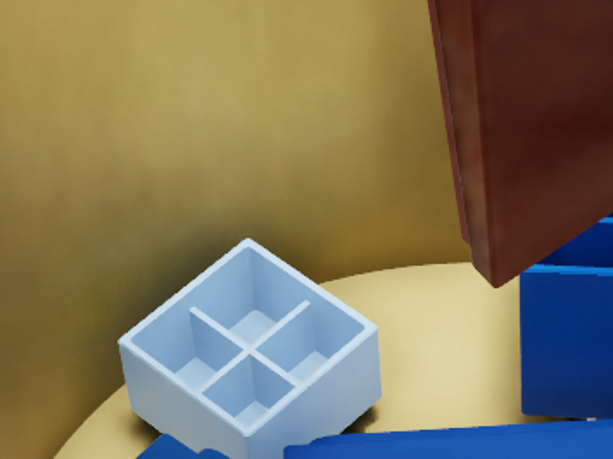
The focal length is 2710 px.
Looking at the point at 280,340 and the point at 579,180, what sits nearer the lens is the point at 579,180.
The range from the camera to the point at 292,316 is 46.5 centimetres.
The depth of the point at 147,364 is 45.5 centimetres.
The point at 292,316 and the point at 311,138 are 3.1 centimetres apart.
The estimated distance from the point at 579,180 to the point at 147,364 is 20.2 centimetres.
